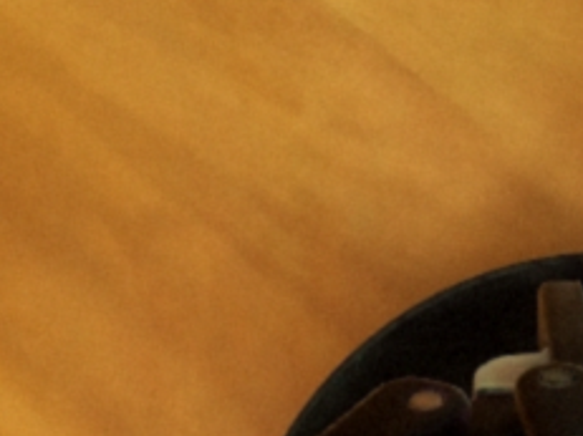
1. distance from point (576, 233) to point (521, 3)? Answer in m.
0.071 metres
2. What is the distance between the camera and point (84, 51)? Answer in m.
0.285 metres
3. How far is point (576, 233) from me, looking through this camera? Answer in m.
0.252 metres
